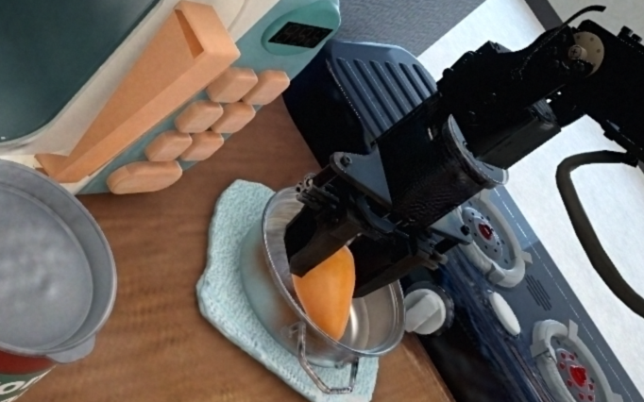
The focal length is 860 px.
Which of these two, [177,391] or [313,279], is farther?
[313,279]

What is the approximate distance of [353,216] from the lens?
410 mm

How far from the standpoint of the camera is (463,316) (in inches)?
20.68

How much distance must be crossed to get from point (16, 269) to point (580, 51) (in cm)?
23.6

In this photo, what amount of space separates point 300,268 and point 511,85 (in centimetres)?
14.0

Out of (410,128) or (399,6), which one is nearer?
(410,128)

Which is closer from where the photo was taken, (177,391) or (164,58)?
(164,58)

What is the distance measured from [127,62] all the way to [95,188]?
8.9 centimetres

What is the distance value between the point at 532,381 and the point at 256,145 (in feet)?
0.728

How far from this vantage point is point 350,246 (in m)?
0.464

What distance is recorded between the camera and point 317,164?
0.575m

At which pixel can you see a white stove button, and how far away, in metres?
[502, 310], 0.535 metres

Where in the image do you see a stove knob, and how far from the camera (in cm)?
(423,301), 52.1 cm

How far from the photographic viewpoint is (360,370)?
18.46 inches

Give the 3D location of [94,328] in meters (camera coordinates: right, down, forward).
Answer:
(-0.067, 0.038, 0.254)

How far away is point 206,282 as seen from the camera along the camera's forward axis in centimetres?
41.8

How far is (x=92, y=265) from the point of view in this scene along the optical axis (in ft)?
0.902

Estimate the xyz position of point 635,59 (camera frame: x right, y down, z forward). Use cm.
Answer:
(12.5, -5.6, 34.4)

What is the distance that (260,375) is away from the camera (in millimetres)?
420
